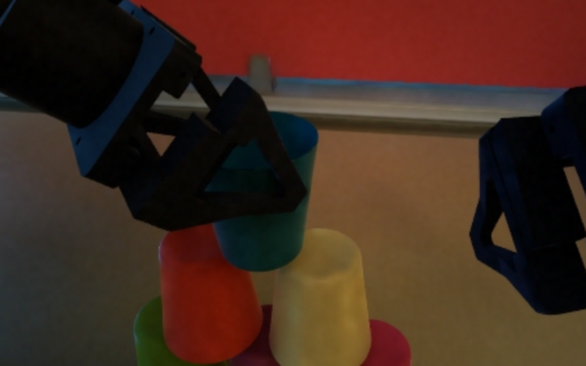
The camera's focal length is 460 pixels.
Query: How far off is the yellow plastic cup @ (x=340, y=337) from whoever took this picture?
Result: Somewhere near 299mm.
Query: Could you estimate how far the spot at (x=193, y=156) is from the camera?
Result: It's roughly 175mm from the lens.
Query: 100mm — is the spot at (x=228, y=249) closer than that to the camera? True or false?
Result: False.
Query: Which one is closer to the lens, the spot at (x=306, y=344) or the spot at (x=47, y=160), in this image?
Result: Looks like the spot at (x=306, y=344).
